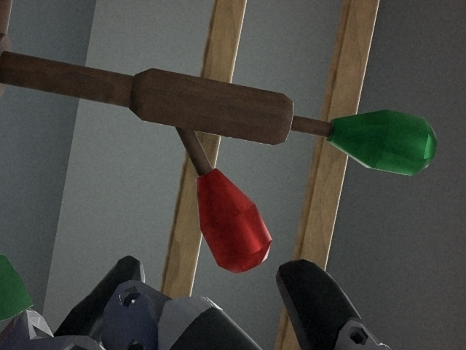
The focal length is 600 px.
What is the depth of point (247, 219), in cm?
14.6
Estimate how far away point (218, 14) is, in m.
0.188
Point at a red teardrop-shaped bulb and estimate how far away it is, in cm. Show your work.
Pixel: (223, 217)
Opposite edges: (185, 129), (252, 268)
Span in pixels = √((252 - 185)² + (268 - 129)²) = 154 px
True span ≈ 3.8 cm
Depth = focal length × true span / span in pixels = 600 × 3.8 / 154 = 14.8 cm
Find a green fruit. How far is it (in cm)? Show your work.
Pixel: (384, 128)
Opposite edges: (358, 162), (368, 112)
Span in pixels = √((368 - 358)² + (162 - 112)²) = 51 px
True span ≈ 1.3 cm
Depth = focal length × true span / span in pixels = 600 × 1.3 / 51 = 15.3 cm
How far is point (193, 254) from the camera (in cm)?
19.2
